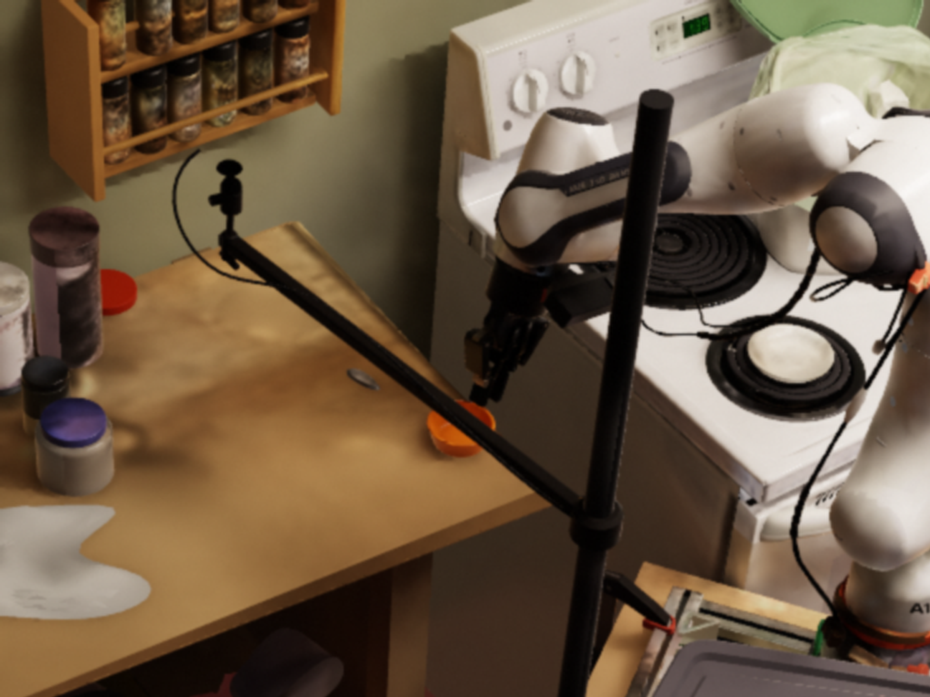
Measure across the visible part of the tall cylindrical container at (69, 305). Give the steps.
Real size ≈ 19.1 cm
Endpoints: (62, 206), (74, 368)
Size in pixels = √((74 - 62)² + (368 - 206)²) = 162 px
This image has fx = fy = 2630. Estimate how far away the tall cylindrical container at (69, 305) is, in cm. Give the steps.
Distance from the camera = focal length × real size / size in pixels = 2630 × 19.1 / 162 = 310.1 cm
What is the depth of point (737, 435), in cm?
303.8
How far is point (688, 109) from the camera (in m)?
3.453
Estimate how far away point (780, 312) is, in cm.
284.6
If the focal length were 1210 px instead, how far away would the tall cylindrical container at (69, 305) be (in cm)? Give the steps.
Distance from the camera = focal length × real size / size in pixels = 1210 × 19.1 / 162 = 142.7 cm
